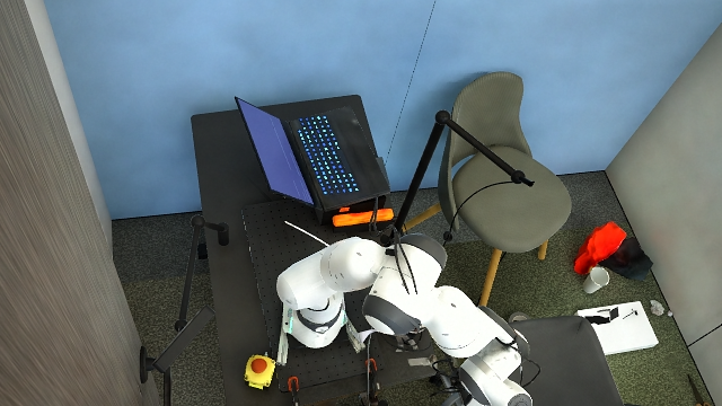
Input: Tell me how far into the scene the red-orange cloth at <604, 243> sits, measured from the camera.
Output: 300 centimeters.
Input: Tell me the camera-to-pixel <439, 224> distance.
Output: 313 centimeters.
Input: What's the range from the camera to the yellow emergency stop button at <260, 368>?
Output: 179 centimeters.
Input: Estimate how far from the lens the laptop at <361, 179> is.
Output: 211 centimeters.
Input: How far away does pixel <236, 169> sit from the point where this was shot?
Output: 224 centimeters.
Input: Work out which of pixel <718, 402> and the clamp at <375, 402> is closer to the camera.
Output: The clamp at <375, 402>.
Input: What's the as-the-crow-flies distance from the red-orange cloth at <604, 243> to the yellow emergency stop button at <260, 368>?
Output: 182 centimeters.
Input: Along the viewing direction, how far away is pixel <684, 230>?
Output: 293 centimeters.
